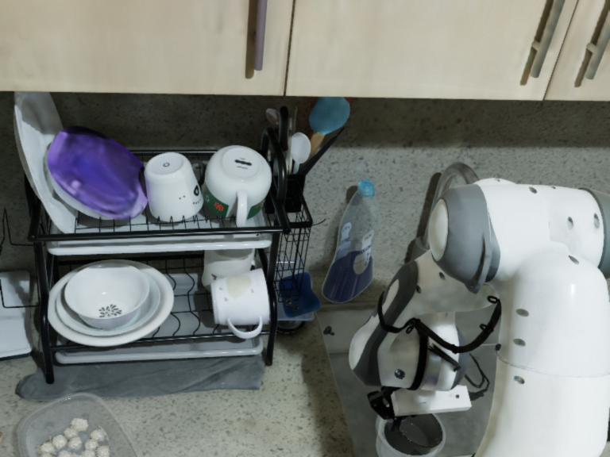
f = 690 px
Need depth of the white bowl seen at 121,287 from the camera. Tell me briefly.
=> Its depth is about 1316 mm.
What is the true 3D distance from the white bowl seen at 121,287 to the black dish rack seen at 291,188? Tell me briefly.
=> About 377 mm.
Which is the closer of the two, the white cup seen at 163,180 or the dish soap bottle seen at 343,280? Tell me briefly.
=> The white cup, I think.
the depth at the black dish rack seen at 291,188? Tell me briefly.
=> 1336 mm or so.
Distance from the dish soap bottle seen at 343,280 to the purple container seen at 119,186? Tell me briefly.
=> Estimated: 539 mm.
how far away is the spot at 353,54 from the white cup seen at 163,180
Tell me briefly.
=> Estimated: 384 mm.
